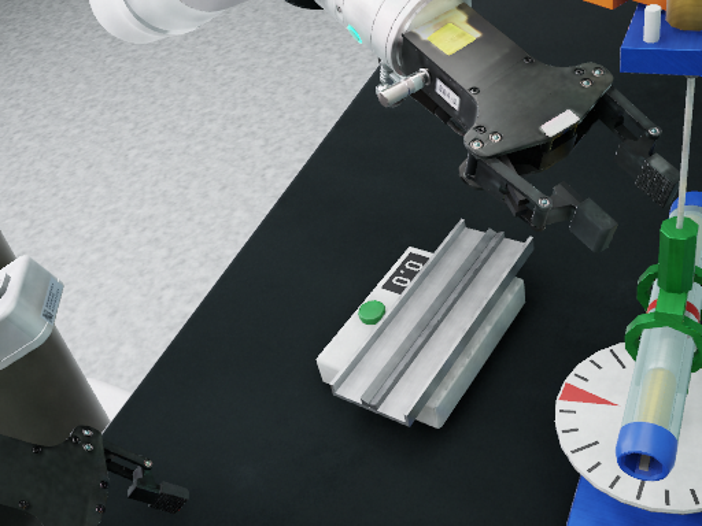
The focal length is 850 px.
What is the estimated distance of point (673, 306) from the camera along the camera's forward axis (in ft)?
1.241

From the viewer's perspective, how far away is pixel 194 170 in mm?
2242

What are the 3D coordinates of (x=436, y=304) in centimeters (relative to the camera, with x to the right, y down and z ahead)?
(6.0, 2.9, 59.4)

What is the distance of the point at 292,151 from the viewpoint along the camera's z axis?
221.9 cm

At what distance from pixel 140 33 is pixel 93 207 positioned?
153.4 centimetres

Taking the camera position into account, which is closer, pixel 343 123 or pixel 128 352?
pixel 343 123

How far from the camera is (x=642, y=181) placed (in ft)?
1.322

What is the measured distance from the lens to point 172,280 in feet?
6.298

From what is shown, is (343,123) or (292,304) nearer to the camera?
(292,304)

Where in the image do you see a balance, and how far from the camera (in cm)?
[410, 378], 55.5 cm

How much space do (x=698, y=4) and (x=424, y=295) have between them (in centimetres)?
34.6

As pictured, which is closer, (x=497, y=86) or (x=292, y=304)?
(x=497, y=86)

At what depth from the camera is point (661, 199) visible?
0.398 meters

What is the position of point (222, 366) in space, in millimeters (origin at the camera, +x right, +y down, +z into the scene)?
(-98, 79, 650)

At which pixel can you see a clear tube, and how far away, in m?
(657, 363), 0.373 m

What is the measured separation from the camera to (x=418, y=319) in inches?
23.35

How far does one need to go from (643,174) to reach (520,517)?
0.226 m

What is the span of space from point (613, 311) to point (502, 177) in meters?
0.267

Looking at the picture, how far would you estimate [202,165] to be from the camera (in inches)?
88.73
